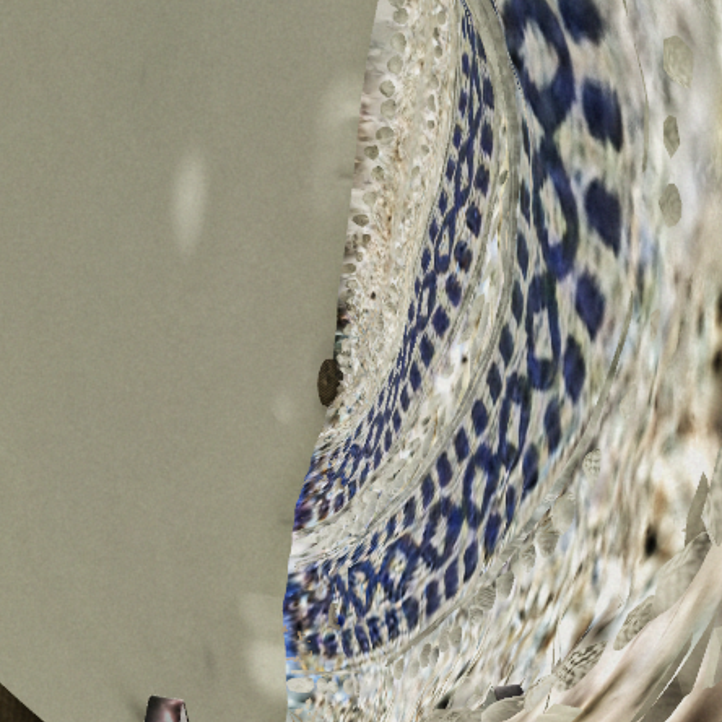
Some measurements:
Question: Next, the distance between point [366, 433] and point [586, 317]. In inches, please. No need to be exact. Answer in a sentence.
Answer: The segment joining point [366, 433] and point [586, 317] has a length of 12 in.

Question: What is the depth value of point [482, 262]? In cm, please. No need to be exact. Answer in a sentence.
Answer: The distance from the camera to point [482, 262] is 24 cm.

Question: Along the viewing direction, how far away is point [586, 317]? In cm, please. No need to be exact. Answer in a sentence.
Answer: In camera coordinates, point [586, 317] has a depth of 12 cm.

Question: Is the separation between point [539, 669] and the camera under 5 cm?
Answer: nope

